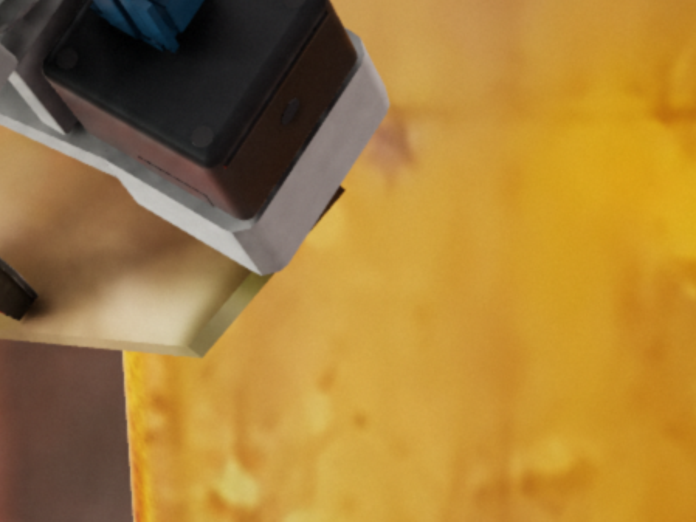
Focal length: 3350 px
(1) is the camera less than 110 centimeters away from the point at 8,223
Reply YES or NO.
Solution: YES
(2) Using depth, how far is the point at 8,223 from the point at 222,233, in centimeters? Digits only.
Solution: 12.5
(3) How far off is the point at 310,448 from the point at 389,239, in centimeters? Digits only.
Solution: 5.9
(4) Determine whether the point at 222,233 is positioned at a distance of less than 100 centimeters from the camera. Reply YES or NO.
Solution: YES
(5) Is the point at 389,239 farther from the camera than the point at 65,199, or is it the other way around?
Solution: point at 389,239
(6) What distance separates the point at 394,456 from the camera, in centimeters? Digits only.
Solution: 79.6
